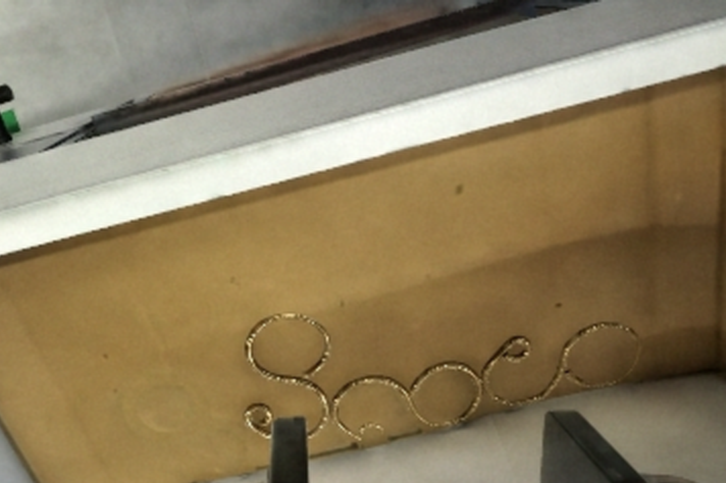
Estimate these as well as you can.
estimated depth of the wire hook at pixel (557, 376)	339 millimetres
Wrist-cam up/down from the gripper's centerline toward the point at (667, 66)	up
the wire hook at pixel (557, 376) horizontal offset from tool tip	right 92 millimetres
end effector tip to the point at (478, 461) distance	161 millimetres
sideways move to the point at (667, 66)	right 71 millimetres
